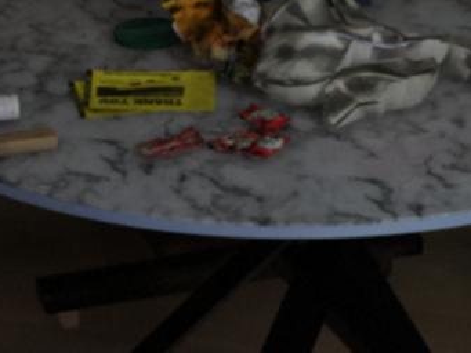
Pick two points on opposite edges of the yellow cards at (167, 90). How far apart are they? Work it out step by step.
Real size ≈ 14.9 cm
Opposite edges: (85, 89), (215, 91)
Size in the image = sqrt((215 - 85)^2 + (91 - 89)^2) = 130 px
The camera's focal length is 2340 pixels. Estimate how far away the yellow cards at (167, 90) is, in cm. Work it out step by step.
Distance from the camera = focal length * real size / size in the image = 2340 * 14.9 / 130 = 268.2 cm
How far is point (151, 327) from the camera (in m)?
3.694
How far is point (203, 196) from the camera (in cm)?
245.5
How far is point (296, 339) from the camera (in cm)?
291.6
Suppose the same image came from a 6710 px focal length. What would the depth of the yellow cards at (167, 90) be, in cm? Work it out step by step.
Distance from the camera = focal length * real size / size in the image = 6710 * 14.9 / 130 = 769.1 cm
